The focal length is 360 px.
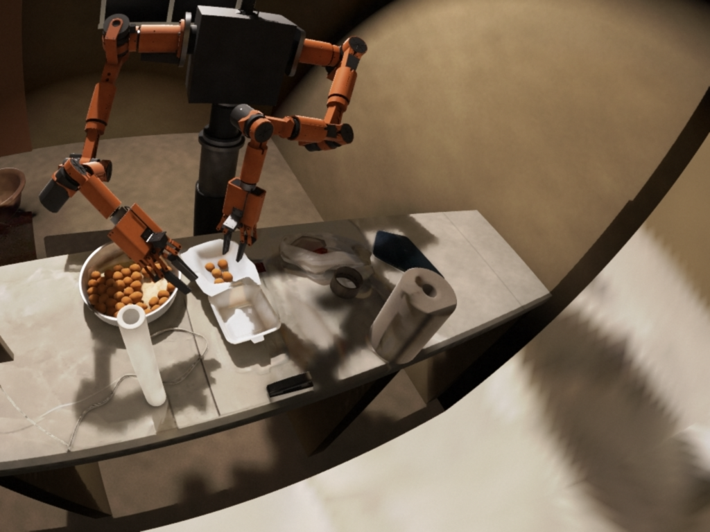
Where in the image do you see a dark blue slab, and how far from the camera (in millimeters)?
(397,258), 1200 millimeters

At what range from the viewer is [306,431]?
5.126 ft

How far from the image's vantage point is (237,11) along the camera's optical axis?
2.709 ft

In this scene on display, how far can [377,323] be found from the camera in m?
0.899

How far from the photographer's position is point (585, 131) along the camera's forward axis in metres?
1.148

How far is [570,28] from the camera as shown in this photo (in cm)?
106.5

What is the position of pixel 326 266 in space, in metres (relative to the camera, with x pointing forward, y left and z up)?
(1.014, 0.081, -0.001)

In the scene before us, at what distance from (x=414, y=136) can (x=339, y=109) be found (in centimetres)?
107.9

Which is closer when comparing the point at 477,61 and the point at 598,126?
the point at 598,126

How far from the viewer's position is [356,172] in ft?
8.120

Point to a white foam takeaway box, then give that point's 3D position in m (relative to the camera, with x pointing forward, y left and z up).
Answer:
(243, 324), at (0.842, 0.272, -0.142)

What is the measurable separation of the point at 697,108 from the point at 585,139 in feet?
1.594

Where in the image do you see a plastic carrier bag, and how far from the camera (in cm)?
(309,240), 109.3 cm

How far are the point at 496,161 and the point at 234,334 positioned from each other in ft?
4.431

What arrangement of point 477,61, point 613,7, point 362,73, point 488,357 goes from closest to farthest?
1. point 613,7
2. point 477,61
3. point 488,357
4. point 362,73

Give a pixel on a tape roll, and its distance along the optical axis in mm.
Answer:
(344,291), 991 mm

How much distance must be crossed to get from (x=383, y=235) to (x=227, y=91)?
70.8 cm

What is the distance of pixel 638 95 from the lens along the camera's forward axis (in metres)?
0.927

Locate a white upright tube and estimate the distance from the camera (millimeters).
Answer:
(143, 353), 490 millimeters

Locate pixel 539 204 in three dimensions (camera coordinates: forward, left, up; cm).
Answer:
(139.2, -78.9, 26.2)

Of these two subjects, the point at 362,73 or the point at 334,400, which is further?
the point at 362,73

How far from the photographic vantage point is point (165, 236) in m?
0.619

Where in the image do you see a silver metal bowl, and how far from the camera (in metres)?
[110,249], 0.806 metres
